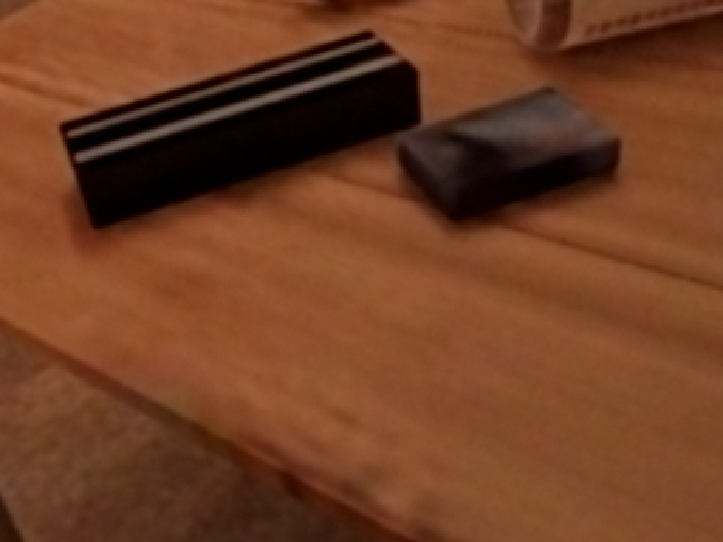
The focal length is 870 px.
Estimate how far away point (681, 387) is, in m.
0.274
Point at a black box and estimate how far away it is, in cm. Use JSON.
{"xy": [291, 95], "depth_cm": 40.3}
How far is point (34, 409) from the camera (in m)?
0.958
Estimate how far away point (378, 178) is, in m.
0.392
